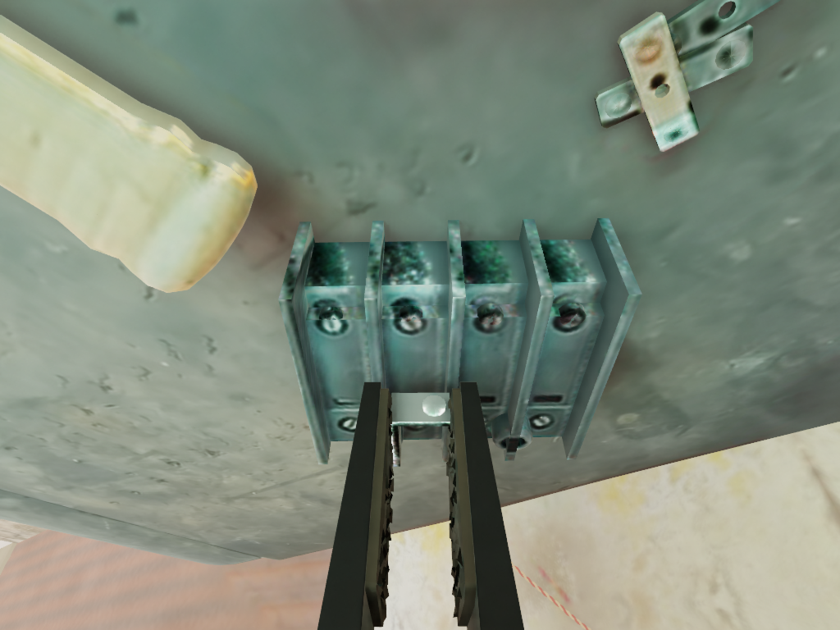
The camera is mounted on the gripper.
Centering the tool tip on the dark ribbed terminal block calls for a sideways translation of 7 mm to the right.
Centering the tool tip on the flat metal strip at (728, 49) calls for a sideways translation of 61 mm to the right.
The remaining forward travel before the fingers are even with the dark ribbed terminal block is 18 mm.
Looking down the gripper's axis, the fingertips are behind the flat metal strip at (728, 49) by 30 mm.
